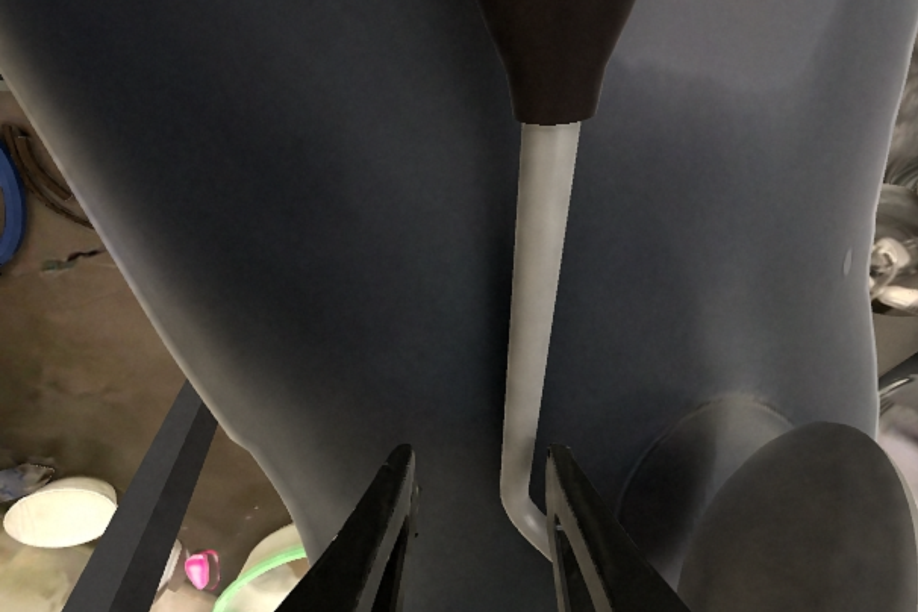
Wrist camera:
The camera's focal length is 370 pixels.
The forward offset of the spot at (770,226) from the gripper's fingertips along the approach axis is 0.05 m.
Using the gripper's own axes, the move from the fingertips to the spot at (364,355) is 0.03 m left, 0.03 m up and 0.01 m forward.
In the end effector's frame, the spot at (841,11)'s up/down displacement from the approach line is 0.10 m up.
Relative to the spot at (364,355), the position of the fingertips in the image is lower.
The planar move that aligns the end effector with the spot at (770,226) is 0.10 m right and 0.04 m up.
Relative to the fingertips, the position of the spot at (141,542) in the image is lower.
